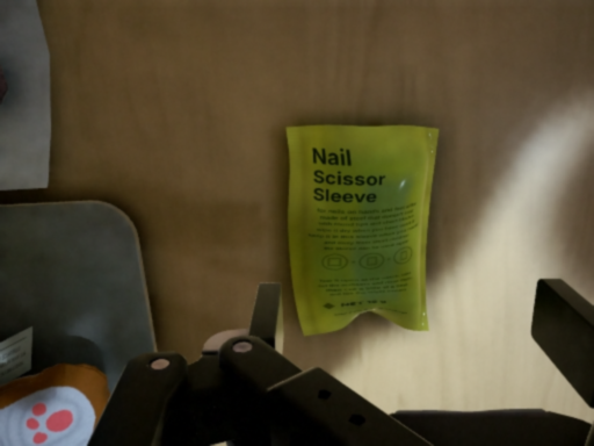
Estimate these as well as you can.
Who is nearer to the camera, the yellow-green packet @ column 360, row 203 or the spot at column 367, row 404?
the spot at column 367, row 404
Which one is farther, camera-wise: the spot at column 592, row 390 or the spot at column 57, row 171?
the spot at column 57, row 171
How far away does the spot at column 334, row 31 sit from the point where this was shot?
approximately 20.2 centimetres
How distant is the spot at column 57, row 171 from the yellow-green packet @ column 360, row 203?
approximately 14.0 centimetres
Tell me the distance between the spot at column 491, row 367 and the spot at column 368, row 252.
approximately 10.2 centimetres
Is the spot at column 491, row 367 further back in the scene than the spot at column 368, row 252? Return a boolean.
true
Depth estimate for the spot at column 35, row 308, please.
approximately 23.6 centimetres
